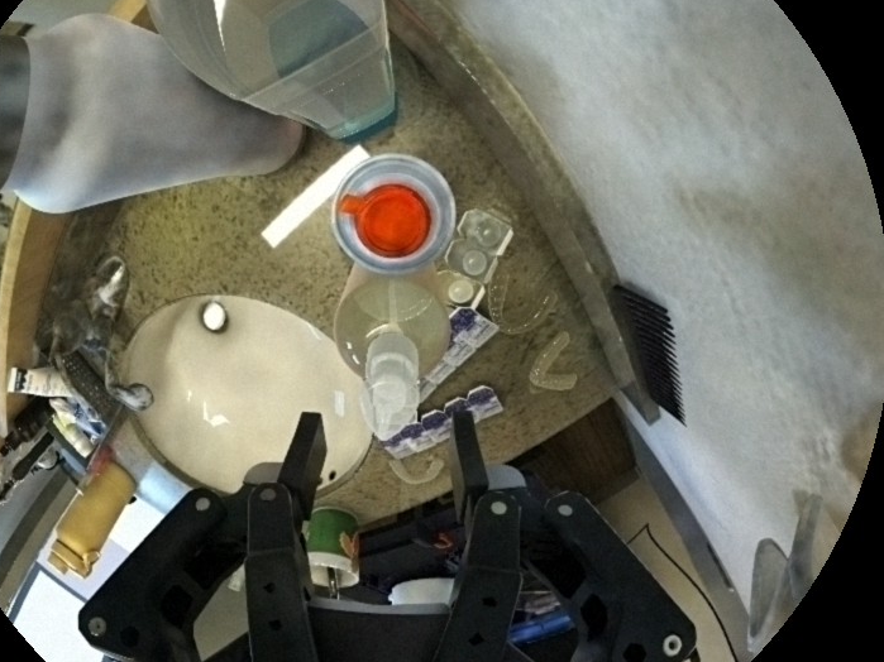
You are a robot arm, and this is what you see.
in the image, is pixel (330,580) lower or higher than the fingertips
lower

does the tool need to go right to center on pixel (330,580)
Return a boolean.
false

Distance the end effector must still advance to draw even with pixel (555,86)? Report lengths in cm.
6.4

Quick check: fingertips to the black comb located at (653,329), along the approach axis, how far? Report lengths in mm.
84

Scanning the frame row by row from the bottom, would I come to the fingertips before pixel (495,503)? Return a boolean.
false

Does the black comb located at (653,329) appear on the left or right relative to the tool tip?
right

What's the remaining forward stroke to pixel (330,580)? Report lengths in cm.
11.7

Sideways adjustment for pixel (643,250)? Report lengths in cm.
right 15.0

